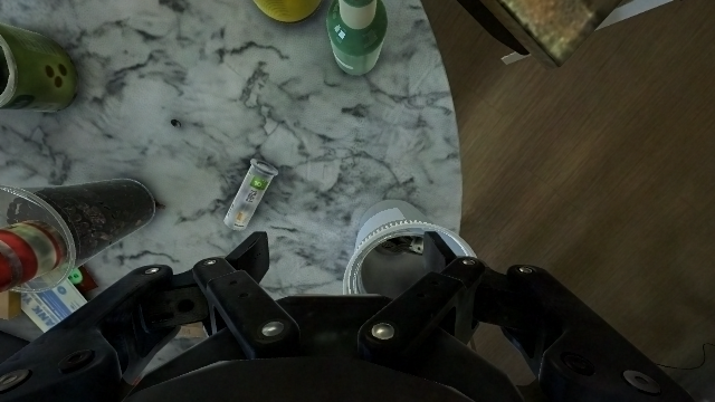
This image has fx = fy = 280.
Q1. What planar nudge makes the fingers point straight at the red jar located at (35, 250)? Report lengths in centimetres. Roughly is fine. Reply in plain English.
A1. Slide 24 centimeters to the left and 3 centimeters down.

Q2. how far do I still have to push forward to be even with the red jar located at (35, 250)
Report lengths in centimetres. Roughly is fine. Reply in plain English.
A2. The red jar located at (35, 250): 4 centimeters.

Q3. Relative to the gripper's current aim, how far over and up or down is the green bottle located at (353, 22)? Report lengths in centimetres. Roughly is fine. Reply in plain English.
A3. Roughly 0 centimeters to the right and 13 centimeters up.

Q4. What three-part shift, in the hand's frame, reaches the spot at pixel (12, 77)? Report lengths in centimetres. Roughly is fine. Reply in plain English.
A4. That's 31 centimeters to the left, 11 centimeters up and 12 centimeters forward.

Q5. is it lined up with the spot at pixel (349, 126) within 3.5 centimeters or not
A5. No.

